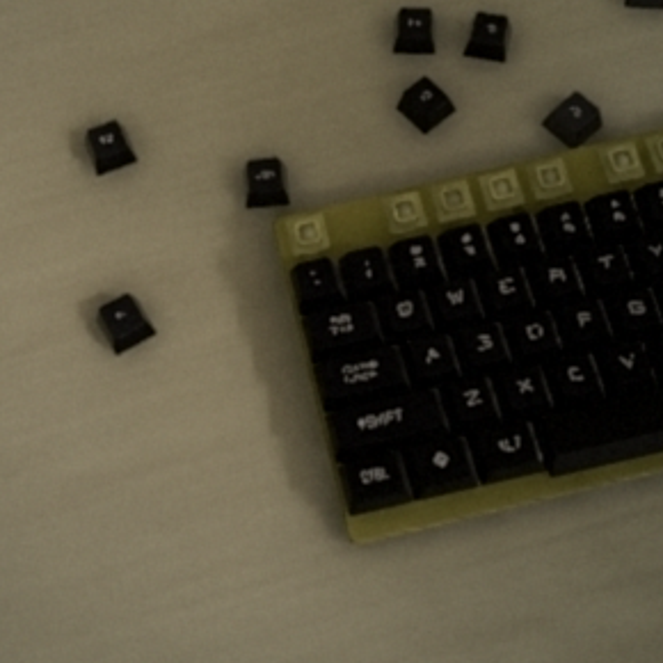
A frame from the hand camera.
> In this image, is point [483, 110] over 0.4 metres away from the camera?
yes
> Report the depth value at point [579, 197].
Roughly 0.544 metres from the viewpoint.
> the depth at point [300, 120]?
It's about 0.580 metres away.
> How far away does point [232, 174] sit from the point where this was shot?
About 0.570 metres from the camera.
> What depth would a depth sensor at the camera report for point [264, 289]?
It's 0.551 metres away.
